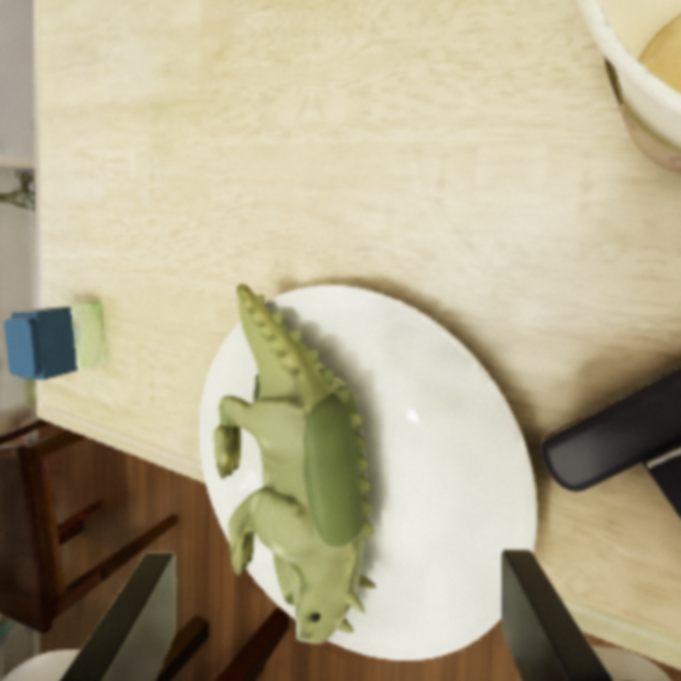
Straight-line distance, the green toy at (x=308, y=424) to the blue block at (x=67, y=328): 19.0 centimetres.
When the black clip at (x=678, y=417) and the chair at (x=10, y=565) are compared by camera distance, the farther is the chair.
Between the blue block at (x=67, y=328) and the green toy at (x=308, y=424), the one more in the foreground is the green toy.
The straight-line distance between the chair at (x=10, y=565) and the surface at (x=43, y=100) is 143.1 centimetres.
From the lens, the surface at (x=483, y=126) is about 18.2 centimetres away.
